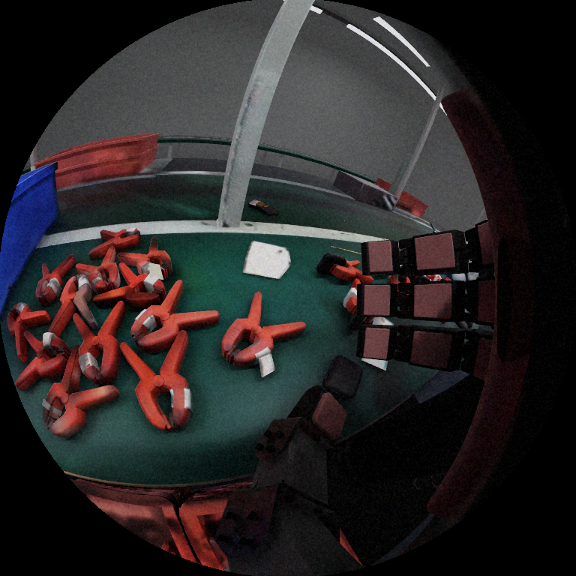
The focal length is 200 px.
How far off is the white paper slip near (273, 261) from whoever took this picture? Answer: 10.9 inches
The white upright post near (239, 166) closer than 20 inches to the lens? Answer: Yes
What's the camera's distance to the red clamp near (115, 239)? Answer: 7.7 inches
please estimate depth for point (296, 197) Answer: 21.6 inches
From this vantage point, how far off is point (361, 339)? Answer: 5.7 inches
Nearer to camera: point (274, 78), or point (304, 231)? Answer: Point (274, 78)
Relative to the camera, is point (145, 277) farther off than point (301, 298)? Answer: No
